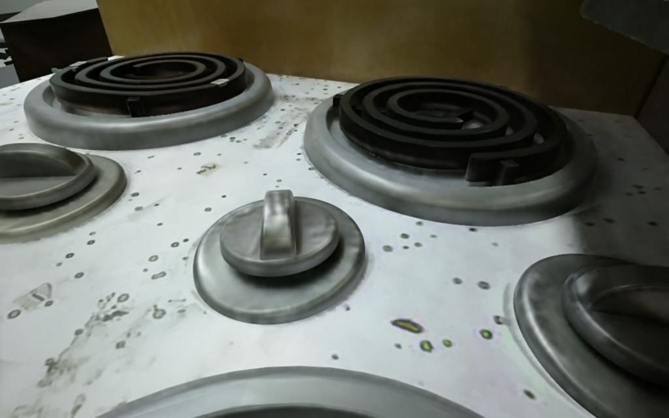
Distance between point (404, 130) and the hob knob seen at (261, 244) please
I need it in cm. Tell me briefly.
It's about 8.7 cm.
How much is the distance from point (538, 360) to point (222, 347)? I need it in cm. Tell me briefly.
My estimate is 7.5 cm.
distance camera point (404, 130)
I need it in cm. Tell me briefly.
I'd estimate 15.3 cm.
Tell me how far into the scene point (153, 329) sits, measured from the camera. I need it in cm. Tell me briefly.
Around 9.1 cm.
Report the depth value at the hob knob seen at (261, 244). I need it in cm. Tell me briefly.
About 9.3 cm.
